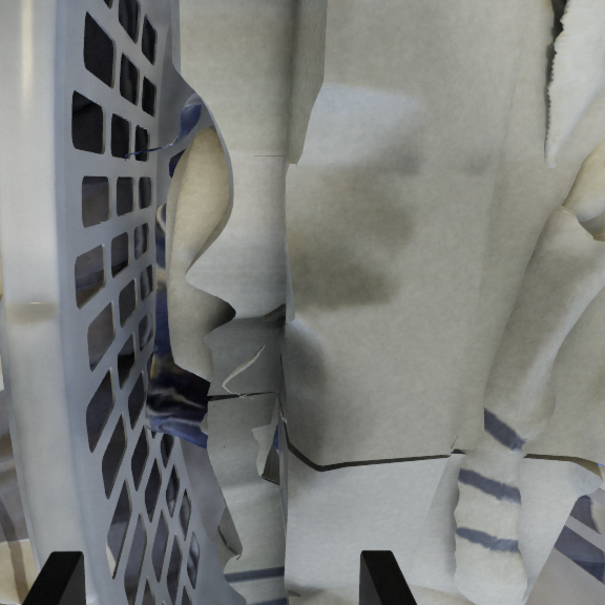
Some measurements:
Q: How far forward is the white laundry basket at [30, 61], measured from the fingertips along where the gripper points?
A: approx. 0.08 m
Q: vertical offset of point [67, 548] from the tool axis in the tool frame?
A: down: 0.05 m
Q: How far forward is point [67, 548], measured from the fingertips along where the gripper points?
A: approx. 0.08 m
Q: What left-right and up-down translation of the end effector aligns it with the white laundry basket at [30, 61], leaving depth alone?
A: left: 0.07 m, up: 0.14 m
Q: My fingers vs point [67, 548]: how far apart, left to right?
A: left: 0.06 m
